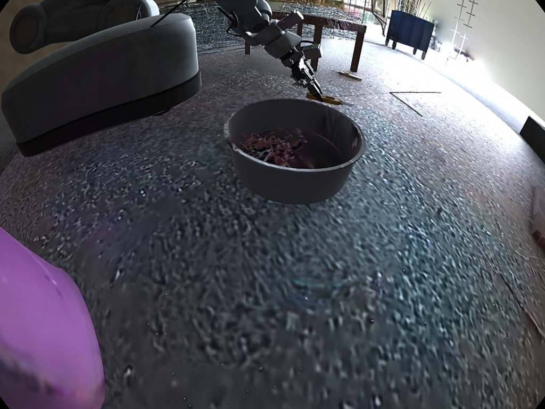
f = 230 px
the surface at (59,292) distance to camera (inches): 7.0
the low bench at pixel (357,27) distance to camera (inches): 27.3
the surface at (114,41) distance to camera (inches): 11.4
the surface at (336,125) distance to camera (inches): 16.3
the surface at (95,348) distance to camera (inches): 7.0
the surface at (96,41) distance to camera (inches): 10.9
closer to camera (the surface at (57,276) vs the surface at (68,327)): surface at (68,327)
